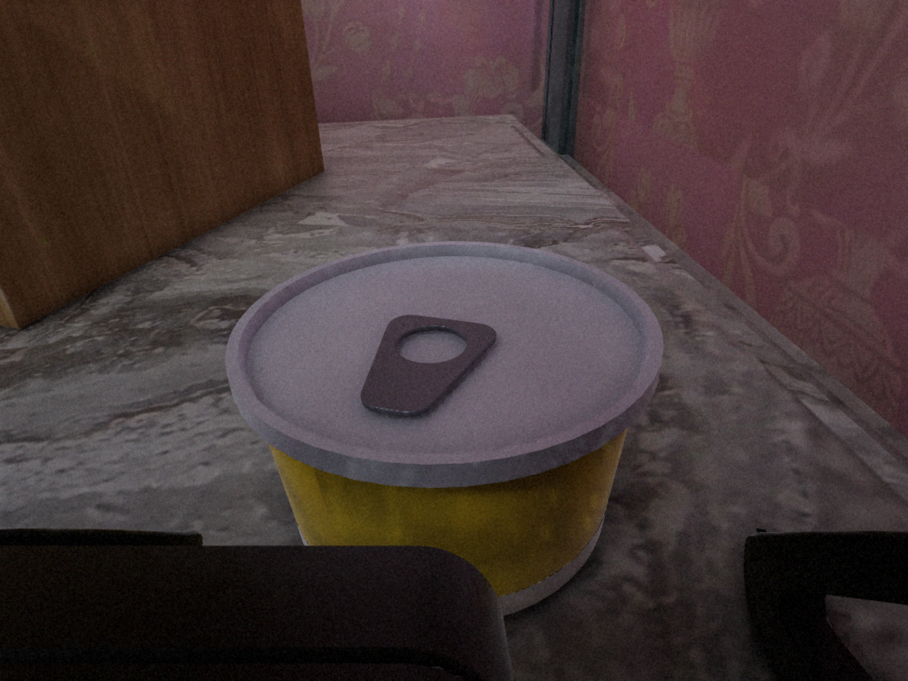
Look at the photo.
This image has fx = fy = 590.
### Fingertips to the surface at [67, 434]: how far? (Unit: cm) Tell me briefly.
Measured from the fingertips, the surface at [67, 434] is 11.1cm away.

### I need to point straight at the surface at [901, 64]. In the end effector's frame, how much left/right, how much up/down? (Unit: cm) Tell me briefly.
Move 14.8cm right and 12.6cm up.

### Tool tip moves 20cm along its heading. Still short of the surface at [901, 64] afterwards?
No

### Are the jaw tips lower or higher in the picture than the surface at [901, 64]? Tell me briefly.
In the picture, the jaw tips appear lower than the surface at [901, 64].

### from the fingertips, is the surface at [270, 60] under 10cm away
No

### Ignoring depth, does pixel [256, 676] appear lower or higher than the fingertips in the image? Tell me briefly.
In the image, pixel [256, 676] appears lower than the fingertips.

